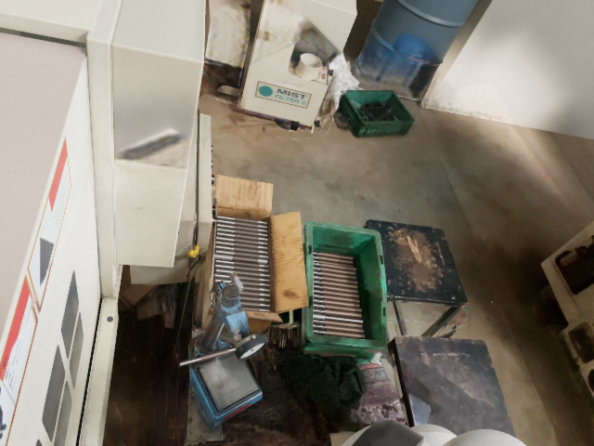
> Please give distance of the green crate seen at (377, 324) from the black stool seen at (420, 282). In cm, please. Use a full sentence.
Measured point to point, the green crate seen at (377, 324) and the black stool seen at (420, 282) are 46.8 centimeters apart.
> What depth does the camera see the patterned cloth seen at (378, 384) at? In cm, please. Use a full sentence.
The camera sees the patterned cloth seen at (378, 384) at a depth of 109.9 centimeters.
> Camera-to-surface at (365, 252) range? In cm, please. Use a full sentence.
The estimated depth of the surface at (365, 252) from the camera is 121.5 centimeters.
